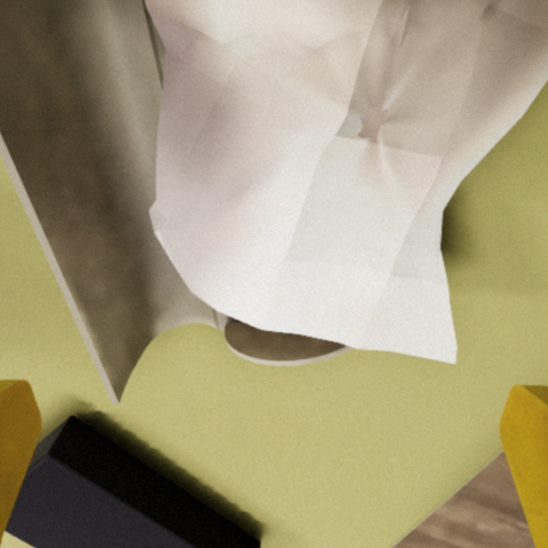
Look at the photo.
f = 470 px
From the camera's viewpoint, the farther of pixel (341, 306) and pixel (240, 381) is pixel (240, 381).
From the viewpoint of this photo, pixel (215, 513) is 27.8 cm away.
The dark box located at (173, 531) lies at roughly 25.1 cm from the camera.
Between pixel (129, 293) and the dark box located at (173, 531), the distance is 14.4 cm.
From pixel (502, 17) to pixel (149, 361) it is 19.2 cm.
